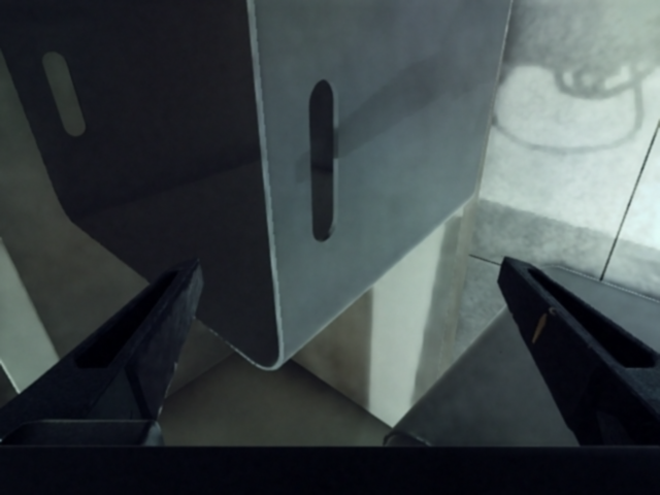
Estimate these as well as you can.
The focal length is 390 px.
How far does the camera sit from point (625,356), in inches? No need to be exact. 3 in
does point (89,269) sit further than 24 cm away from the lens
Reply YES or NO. YES
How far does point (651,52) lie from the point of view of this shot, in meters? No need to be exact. 0.32 m
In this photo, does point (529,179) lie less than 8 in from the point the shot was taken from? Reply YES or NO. NO
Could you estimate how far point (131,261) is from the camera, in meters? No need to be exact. 0.35 m
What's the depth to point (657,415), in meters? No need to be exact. 0.07 m
